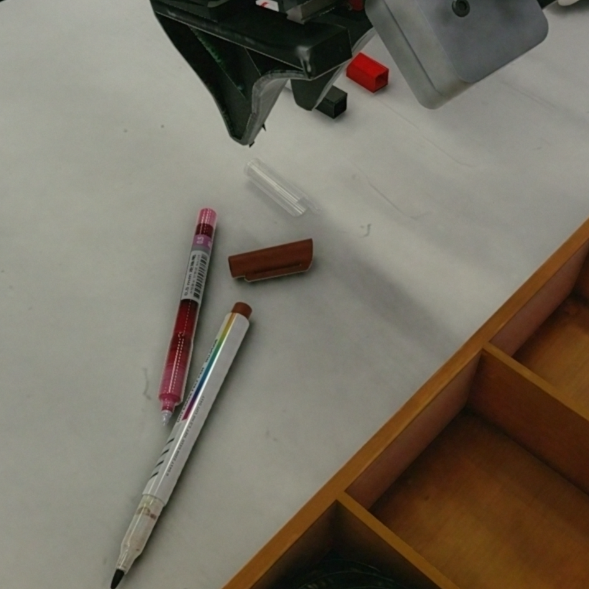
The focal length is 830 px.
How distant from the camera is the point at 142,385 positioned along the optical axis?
362mm

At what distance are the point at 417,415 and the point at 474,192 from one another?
0.586 feet

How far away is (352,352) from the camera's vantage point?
373 mm

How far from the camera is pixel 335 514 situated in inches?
11.22

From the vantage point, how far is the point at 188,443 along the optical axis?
0.335 m

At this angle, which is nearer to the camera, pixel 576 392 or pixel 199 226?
pixel 576 392

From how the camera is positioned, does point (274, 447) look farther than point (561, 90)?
No

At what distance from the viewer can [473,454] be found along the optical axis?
0.333m

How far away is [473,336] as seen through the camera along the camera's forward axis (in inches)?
12.49

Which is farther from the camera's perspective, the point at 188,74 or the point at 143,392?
the point at 188,74

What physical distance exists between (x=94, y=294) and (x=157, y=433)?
3.30 inches

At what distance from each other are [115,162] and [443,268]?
187mm

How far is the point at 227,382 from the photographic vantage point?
36.3 cm

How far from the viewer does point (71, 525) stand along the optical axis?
32.2cm

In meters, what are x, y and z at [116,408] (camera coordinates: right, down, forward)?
(-0.076, 0.049, 0.355)

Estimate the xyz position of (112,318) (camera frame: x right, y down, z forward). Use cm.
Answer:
(-8.5, 1.1, 38.5)

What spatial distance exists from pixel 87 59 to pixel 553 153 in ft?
0.930
